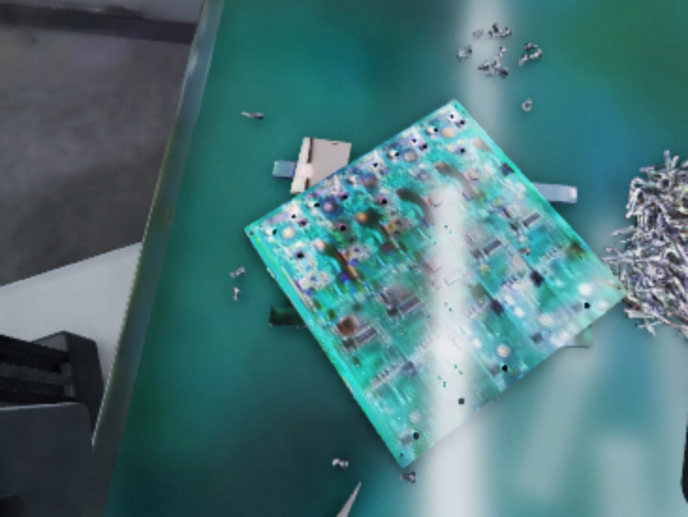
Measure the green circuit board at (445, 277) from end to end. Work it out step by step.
Real size ≈ 14.8 cm
Edges: (362, 156), (516, 381)
Size in pixels = √((516 − 362)² + (381 − 156)²) = 273 px
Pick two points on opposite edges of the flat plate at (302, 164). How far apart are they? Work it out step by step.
Real size ≈ 4.0 cm
Edges: (282, 178), (339, 142)
Size in pixels = √((339 − 282)² + (178 − 142)²) = 67 px
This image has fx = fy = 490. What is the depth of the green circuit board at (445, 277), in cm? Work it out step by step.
Depth = focal length × real size ÷ size in pixels = 490 × 14.8 ÷ 273 = 26.6 cm
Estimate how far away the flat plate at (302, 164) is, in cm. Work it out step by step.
Depth = focal length × real size ÷ size in pixels = 490 × 4.0 ÷ 67 = 29.3 cm
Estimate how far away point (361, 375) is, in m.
0.245
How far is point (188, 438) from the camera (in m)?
0.242
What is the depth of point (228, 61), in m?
0.311
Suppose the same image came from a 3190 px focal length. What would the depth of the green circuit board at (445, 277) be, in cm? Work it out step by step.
Depth = focal length × real size ÷ size in pixels = 3190 × 14.8 ÷ 273 = 172.9 cm
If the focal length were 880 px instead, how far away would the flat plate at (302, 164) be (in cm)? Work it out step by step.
Depth = focal length × real size ÷ size in pixels = 880 × 4.0 ÷ 67 = 52.5 cm
